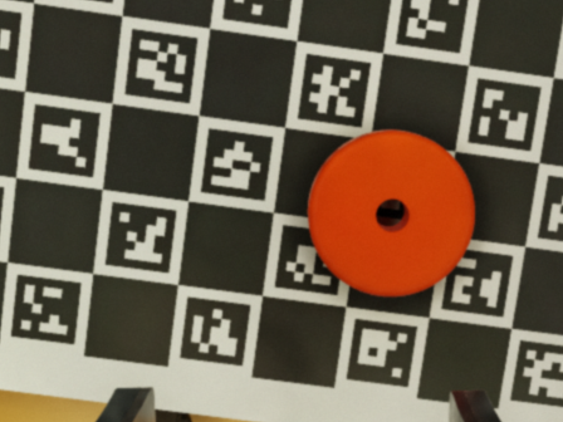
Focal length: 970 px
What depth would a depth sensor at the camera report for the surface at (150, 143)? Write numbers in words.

Twenty-two centimetres.

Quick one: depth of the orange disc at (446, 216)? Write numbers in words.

Twenty-two centimetres.

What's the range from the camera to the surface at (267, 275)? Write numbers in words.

Twenty-three centimetres.

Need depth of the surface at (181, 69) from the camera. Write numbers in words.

Twenty-two centimetres.

